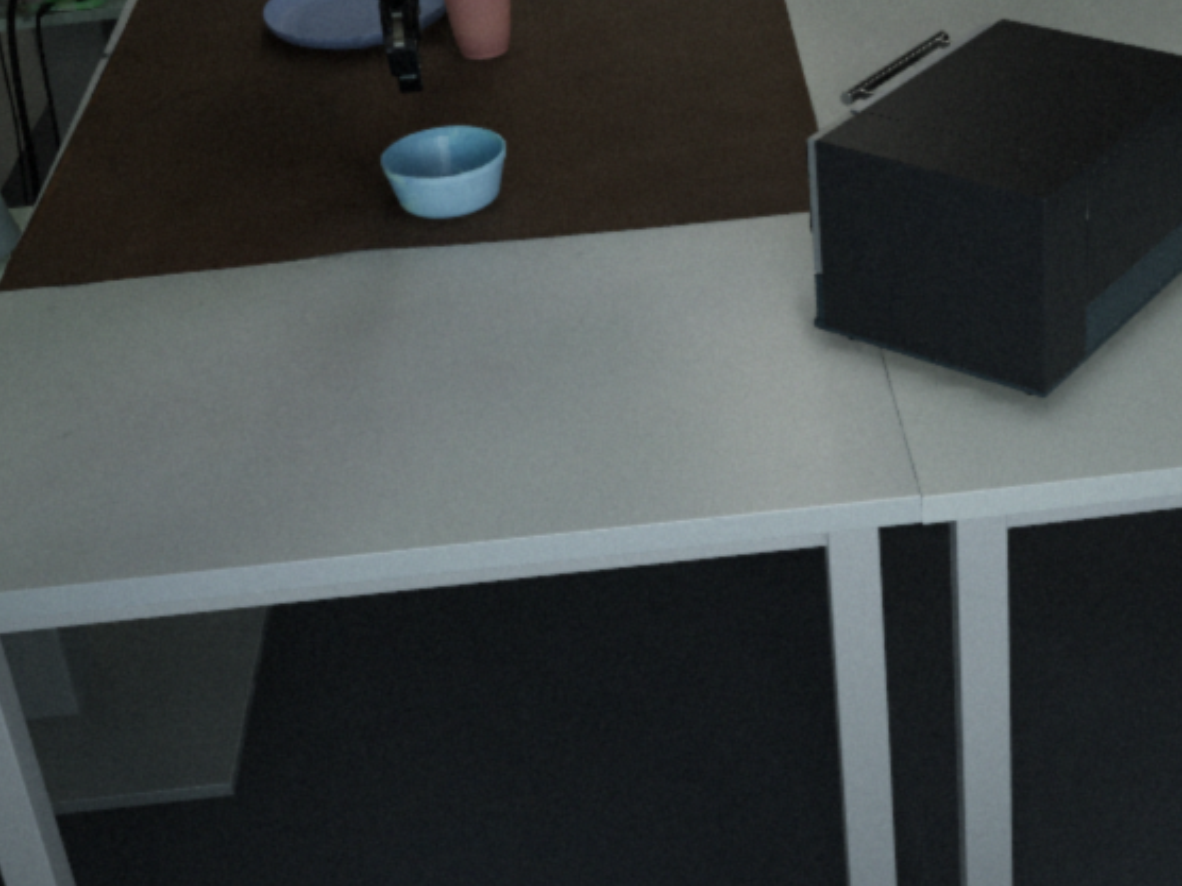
width of the light blue bowl at (456, 160) (centimeters): 11
distance camera to the black box at (1012, 151) (centimeters): 165
